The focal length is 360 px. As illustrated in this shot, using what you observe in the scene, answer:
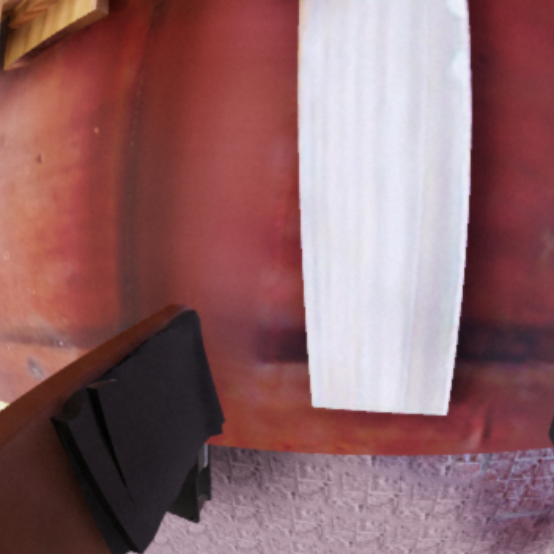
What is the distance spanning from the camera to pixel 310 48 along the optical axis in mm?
82

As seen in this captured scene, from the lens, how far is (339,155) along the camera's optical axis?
0.09 metres

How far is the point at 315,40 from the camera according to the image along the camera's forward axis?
0.08 meters

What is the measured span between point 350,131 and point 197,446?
78 mm

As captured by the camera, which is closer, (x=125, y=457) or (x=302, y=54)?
(x=125, y=457)

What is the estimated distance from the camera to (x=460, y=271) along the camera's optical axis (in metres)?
0.08

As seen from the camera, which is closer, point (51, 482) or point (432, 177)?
point (51, 482)

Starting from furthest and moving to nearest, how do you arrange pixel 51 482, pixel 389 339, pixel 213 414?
pixel 389 339 → pixel 213 414 → pixel 51 482

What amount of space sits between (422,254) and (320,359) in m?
0.04

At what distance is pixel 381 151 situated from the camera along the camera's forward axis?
8.3 centimetres

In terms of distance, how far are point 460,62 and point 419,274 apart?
5.7 centimetres

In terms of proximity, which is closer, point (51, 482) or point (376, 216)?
point (51, 482)

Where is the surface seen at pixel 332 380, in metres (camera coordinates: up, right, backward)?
(-0.030, 0.016, -0.101)

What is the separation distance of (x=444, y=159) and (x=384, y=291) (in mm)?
37

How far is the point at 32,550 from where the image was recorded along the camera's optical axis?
0.03 m

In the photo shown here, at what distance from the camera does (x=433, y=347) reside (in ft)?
0.30

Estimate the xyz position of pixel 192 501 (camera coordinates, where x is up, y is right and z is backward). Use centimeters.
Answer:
(-55.3, -24.4, -79.6)

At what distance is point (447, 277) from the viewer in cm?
8.5

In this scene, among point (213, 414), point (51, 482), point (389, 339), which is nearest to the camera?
point (51, 482)

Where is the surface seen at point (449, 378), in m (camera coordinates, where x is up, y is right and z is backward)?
(-0.028, 0.048, -0.091)

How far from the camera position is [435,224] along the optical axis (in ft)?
0.27

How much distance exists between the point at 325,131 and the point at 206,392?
0.07 metres
